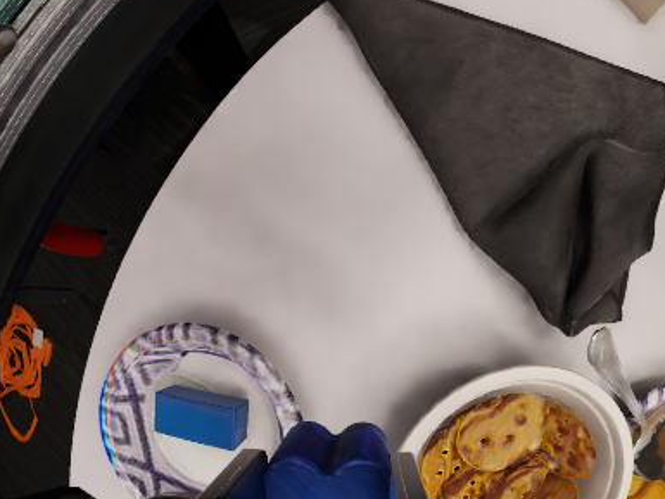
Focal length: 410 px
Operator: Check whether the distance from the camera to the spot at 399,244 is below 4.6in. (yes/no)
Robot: No.
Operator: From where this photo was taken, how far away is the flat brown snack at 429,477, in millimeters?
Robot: 225
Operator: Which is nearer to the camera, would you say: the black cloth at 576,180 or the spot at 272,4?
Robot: black cloth at 576,180
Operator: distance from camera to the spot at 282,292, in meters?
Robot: 0.272
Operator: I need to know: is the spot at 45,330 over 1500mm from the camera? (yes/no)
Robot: No.
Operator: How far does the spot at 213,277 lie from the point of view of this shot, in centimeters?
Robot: 27.9
